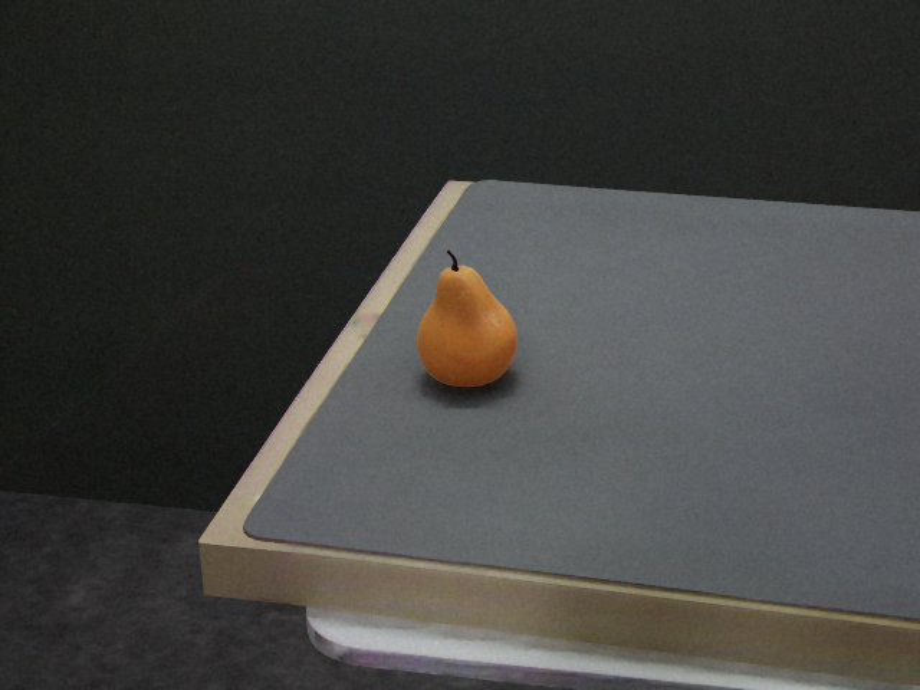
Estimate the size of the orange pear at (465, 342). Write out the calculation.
Actual size ≈ 7.6 cm
Opposite edges: (449, 385), (487, 286)
Size in pixels = √((487 - 449)² + (385 - 286)²) = 106 px
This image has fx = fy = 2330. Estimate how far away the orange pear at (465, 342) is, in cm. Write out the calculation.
Distance = focal length × actual size / size in pixels = 2330 × 7.6 / 106 = 167.1 cm
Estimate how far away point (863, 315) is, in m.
1.763
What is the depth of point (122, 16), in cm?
277.7
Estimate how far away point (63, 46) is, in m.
2.815
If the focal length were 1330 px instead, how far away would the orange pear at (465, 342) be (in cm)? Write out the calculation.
Distance = focal length × actual size / size in pixels = 1330 × 7.6 / 106 = 95.4 cm
